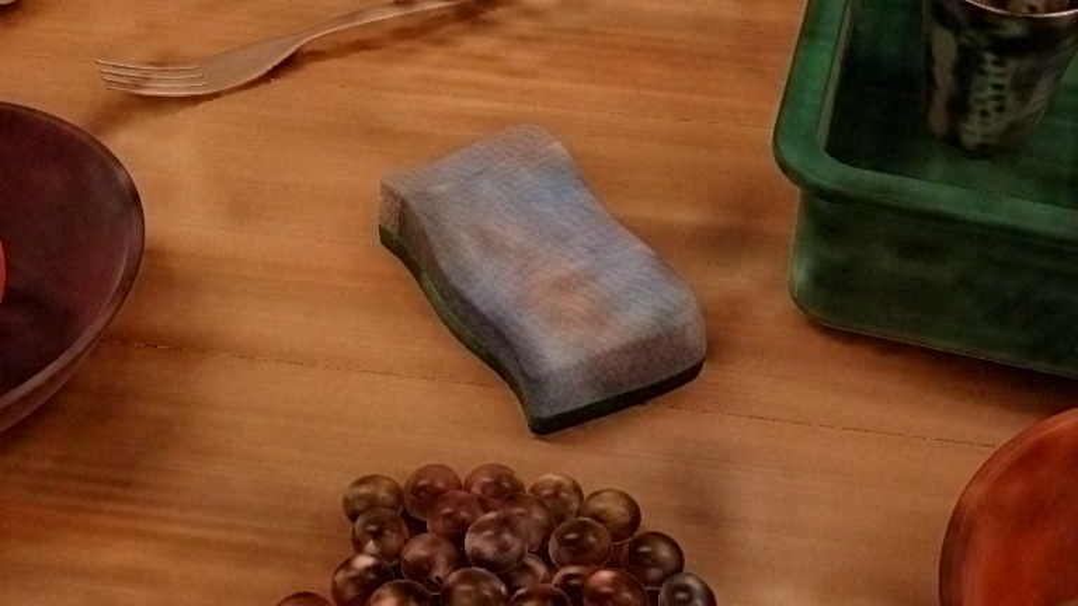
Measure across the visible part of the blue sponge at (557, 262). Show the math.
Real size ≈ 6.9 cm
Edges: (459, 342), (613, 217)
Apparent size = sqrt((613 - 459)^2 + (342 - 217)^2) = 198 px
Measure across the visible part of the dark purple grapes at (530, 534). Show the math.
Real size ≈ 9.5 cm
Edges: (350, 534), (664, 534)
Apparent size = 664 - 350 = 314 px
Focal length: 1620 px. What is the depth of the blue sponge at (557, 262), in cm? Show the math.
Depth = focal length * real size / apparent size = 1620 * 6.9 / 198 = 56.5 cm
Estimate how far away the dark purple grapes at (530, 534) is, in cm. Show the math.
Depth = focal length * real size / apparent size = 1620 * 9.5 / 314 = 49.0 cm
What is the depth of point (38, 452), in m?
0.536
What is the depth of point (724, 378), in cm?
55.8
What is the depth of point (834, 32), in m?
0.562
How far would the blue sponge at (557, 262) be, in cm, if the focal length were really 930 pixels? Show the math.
Depth = focal length * real size / apparent size = 930 * 6.9 / 198 = 32.4 cm
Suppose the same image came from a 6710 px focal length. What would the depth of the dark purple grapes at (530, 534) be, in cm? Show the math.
Depth = focal length * real size / apparent size = 6710 * 9.5 / 314 = 203.0 cm
